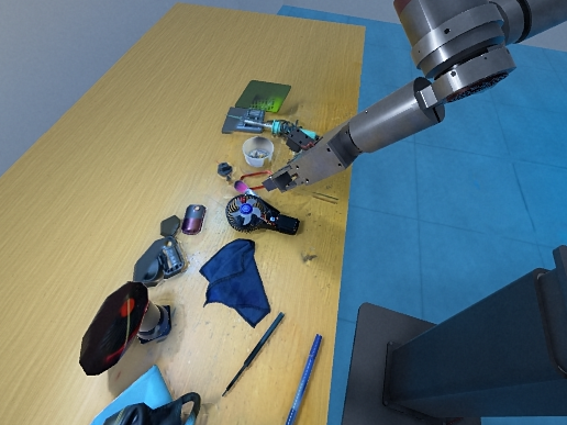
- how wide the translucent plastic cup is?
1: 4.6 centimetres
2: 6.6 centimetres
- 2
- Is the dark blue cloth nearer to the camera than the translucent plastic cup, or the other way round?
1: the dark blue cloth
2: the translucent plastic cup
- 1
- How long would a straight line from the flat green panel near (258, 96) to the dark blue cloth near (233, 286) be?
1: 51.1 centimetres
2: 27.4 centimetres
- 1
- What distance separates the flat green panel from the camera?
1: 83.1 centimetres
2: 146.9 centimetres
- 1
